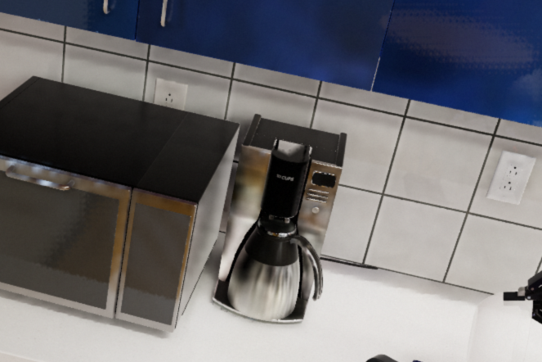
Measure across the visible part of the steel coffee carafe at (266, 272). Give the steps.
Physical size ≈ 19.3 cm
Edge pixels: (234, 265), (322, 284)
Size in the image = √((322 - 234)² + (284 - 265)²) = 90 px
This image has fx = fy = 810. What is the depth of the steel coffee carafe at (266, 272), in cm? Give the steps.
Depth = focal length × physical size / size in the image = 810 × 19.3 / 90 = 173.7 cm
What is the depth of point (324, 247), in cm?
204.1
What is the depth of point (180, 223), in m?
1.523
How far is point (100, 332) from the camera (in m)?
1.656
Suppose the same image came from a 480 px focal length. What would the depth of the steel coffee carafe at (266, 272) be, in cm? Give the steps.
Depth = focal length × physical size / size in the image = 480 × 19.3 / 90 = 102.9 cm
